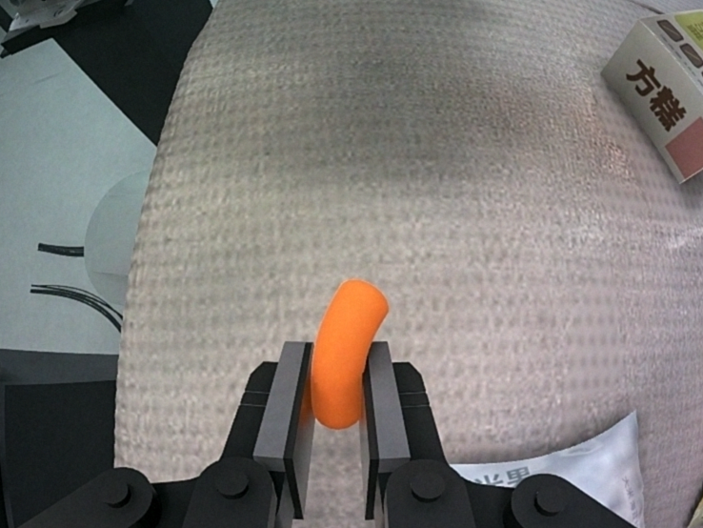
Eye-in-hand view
camera range gap pixel x=384, y=108 over pixel x=523, y=505 - 6.2 inches.
camera range gap pixel x=332, y=36 over pixel x=238, y=352 - 1.7 inches.
measured depth of pixel x=463, y=185 - 7.3 inches.
